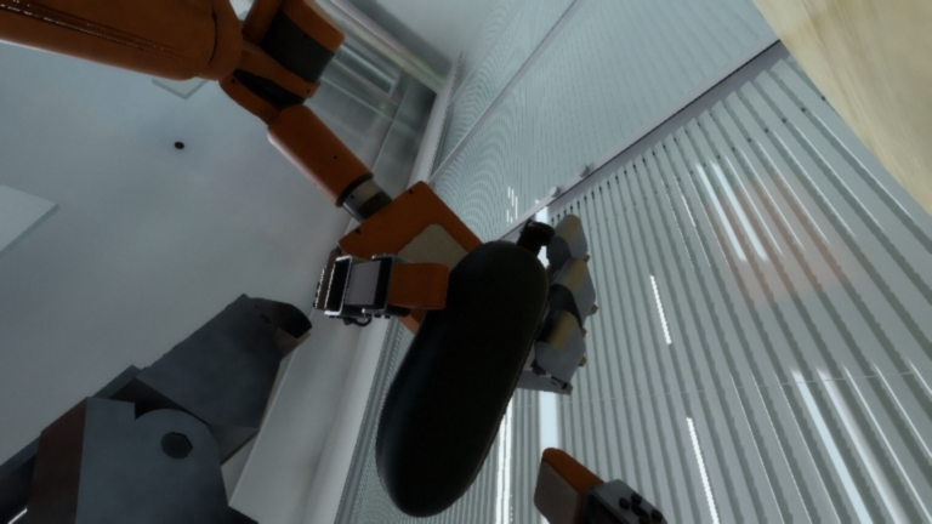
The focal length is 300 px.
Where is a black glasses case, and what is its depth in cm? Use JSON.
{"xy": [500, 302], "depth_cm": 16.9}
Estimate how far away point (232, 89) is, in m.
0.268
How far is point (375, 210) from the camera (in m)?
0.291
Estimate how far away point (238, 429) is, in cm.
6.2
